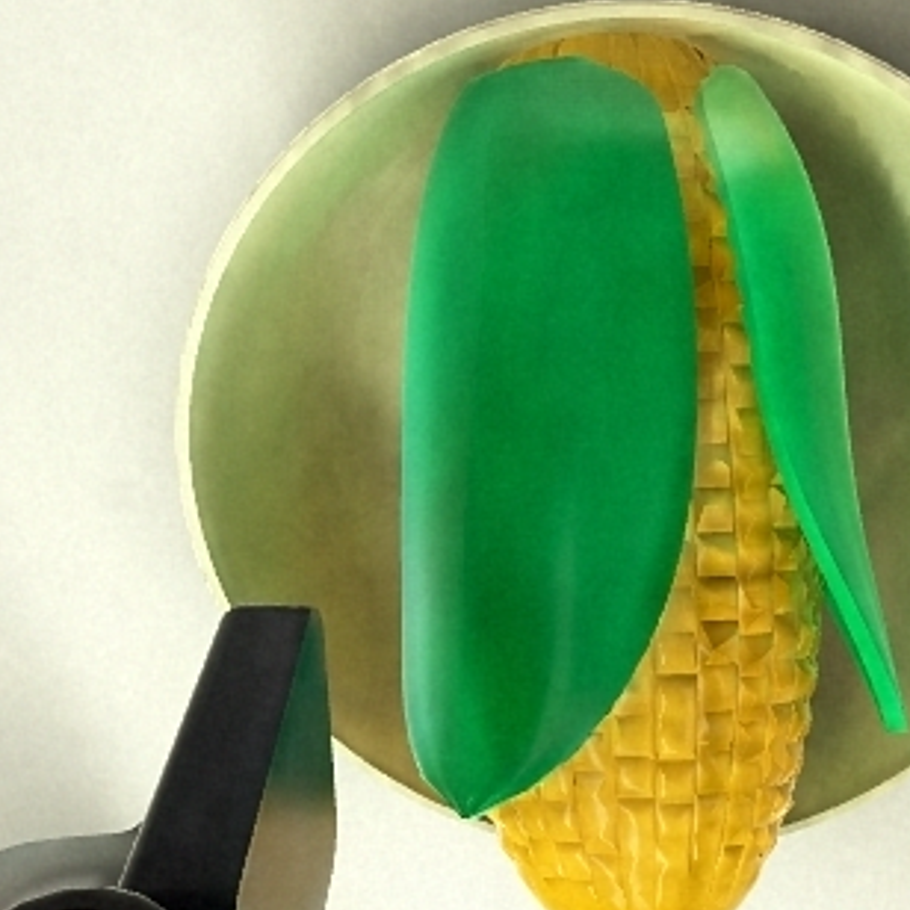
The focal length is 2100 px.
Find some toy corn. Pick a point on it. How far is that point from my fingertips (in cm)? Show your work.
Where the fingertips would meet: at (673, 699), depth ≈ 16.0 cm
Toy corn: at (633, 494), depth ≈ 17.1 cm
Forward = object depth - fingertip depth = 17.1 - 16.0 = 1.1 cm
Right of the fingertips ≈ -0.3 cm
Down from the fingertips ≈ -1.6 cm
Distance = √(forward² + right² + down²) = √(1.1² + (-0.3)² + (-1.6)²) = 2.0 cm
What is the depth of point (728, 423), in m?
0.177
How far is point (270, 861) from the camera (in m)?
0.132
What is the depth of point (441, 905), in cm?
25.2
